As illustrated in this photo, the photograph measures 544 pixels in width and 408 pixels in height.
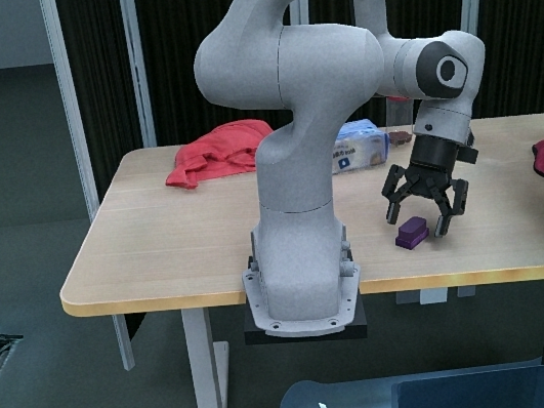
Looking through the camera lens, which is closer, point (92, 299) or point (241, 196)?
point (92, 299)

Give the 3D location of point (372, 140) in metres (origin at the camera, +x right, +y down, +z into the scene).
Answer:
(0.220, -0.138, 1.391)

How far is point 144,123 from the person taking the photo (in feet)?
6.21

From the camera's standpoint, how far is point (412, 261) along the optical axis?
1051 mm

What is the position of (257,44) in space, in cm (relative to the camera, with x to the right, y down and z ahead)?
(-1.8, -20.3, 80.6)

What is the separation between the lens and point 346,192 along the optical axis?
4.288 feet

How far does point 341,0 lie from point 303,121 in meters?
1.12

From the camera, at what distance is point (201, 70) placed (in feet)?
2.75

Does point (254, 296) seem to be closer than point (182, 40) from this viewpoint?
Yes

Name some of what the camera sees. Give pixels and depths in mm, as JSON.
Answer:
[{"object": "red cloth", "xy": [212, 161], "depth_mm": 1461}, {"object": "purple block", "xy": [415, 231], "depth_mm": 1080}]

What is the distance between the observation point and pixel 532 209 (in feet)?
3.87

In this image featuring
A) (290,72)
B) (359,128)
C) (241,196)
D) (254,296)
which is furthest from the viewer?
(359,128)

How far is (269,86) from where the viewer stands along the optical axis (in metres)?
0.82

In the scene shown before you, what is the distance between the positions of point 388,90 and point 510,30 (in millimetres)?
978

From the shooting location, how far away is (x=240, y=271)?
1066mm

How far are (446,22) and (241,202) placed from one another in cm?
99.1

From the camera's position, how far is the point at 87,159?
146.0 centimetres
